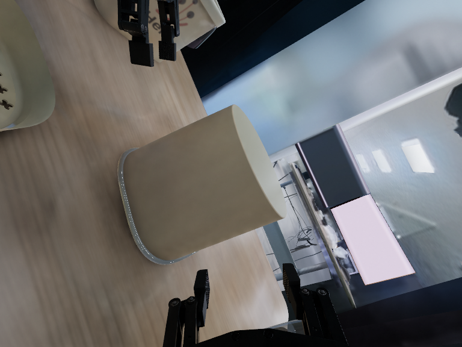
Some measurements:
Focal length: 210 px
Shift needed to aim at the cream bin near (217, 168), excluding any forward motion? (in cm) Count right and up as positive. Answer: [-2.2, +7.5]
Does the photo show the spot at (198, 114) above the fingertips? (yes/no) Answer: yes
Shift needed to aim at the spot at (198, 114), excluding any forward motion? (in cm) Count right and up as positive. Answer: [-8.4, +13.0]
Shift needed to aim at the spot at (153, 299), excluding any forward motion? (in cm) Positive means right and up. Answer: [-8.2, -4.4]
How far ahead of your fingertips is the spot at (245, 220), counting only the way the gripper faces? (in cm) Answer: 4.1
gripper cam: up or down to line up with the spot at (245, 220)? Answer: up
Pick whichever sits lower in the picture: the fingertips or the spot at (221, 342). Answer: the spot at (221, 342)
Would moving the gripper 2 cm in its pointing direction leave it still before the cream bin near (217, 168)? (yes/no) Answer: yes
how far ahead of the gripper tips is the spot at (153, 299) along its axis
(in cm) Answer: 2.9
